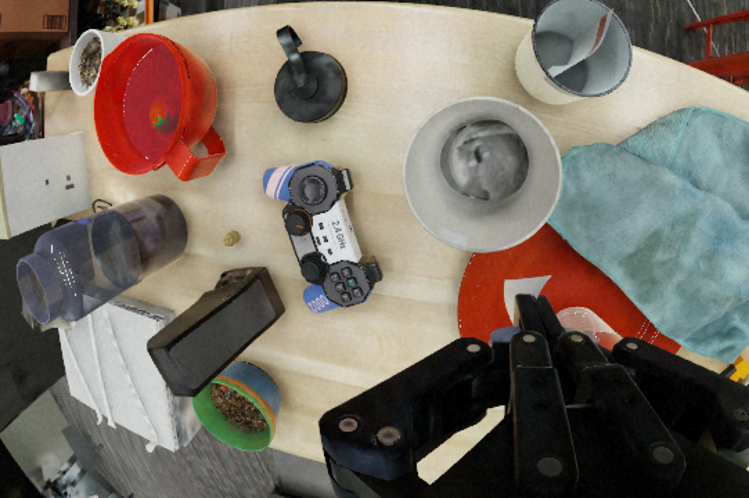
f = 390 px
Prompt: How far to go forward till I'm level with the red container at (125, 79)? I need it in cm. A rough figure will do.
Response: 16cm

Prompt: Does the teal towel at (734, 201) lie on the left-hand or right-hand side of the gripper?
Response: right

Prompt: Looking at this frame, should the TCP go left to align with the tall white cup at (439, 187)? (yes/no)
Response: yes

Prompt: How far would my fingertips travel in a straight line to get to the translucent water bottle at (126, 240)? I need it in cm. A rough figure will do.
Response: 37cm

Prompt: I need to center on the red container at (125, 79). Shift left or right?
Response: left

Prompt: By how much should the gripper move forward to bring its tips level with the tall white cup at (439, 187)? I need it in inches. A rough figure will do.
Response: 7in

